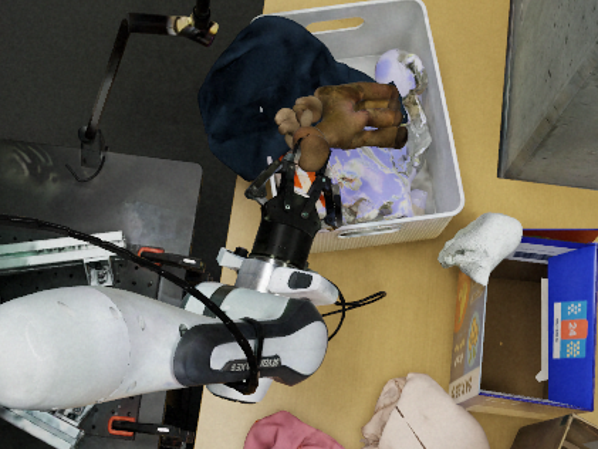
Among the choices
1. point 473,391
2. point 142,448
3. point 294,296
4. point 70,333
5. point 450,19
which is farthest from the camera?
point 450,19

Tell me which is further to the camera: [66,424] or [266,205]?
[66,424]

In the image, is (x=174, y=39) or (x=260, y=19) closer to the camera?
(x=260, y=19)

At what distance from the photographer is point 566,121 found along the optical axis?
1.25 meters

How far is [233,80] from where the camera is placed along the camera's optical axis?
1.35m

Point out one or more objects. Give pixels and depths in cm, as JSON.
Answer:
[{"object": "light grey cloth", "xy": [480, 239], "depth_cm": 119.5}, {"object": "brown plush animal", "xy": [382, 112], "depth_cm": 120.7}, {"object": "pale pink cloth", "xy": [414, 436], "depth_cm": 127.1}, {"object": "crumpled plastic bag", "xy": [419, 142], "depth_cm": 135.0}]

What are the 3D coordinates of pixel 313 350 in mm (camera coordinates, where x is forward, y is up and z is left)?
(927, -141, -16)

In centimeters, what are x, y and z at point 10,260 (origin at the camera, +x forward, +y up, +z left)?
(127.9, -5.6, 44.7)

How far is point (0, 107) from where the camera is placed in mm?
2319

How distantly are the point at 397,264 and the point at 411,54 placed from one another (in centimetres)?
35.9

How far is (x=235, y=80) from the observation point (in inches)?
53.23

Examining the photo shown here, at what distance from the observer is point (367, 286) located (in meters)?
1.42

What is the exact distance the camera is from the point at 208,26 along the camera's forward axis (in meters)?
1.27

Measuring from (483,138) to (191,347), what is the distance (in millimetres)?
886

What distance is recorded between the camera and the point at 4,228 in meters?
1.35

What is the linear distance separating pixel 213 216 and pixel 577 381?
126.1 cm

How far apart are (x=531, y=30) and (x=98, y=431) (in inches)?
37.78

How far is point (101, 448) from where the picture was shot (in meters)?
1.25
